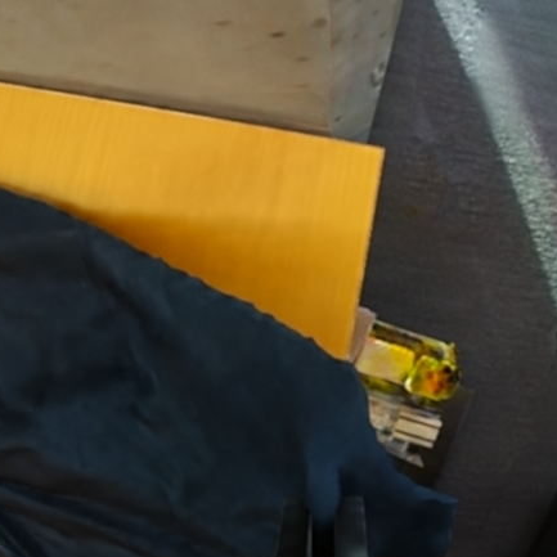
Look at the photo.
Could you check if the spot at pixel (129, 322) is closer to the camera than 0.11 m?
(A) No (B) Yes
A
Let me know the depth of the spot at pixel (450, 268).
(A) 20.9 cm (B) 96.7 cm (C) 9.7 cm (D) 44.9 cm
B
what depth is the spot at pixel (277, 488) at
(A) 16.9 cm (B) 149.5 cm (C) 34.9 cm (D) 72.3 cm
A
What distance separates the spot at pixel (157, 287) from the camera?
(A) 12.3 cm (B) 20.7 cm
B
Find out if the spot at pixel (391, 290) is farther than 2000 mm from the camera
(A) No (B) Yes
A
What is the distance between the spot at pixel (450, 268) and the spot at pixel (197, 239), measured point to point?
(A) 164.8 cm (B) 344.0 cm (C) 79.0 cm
C
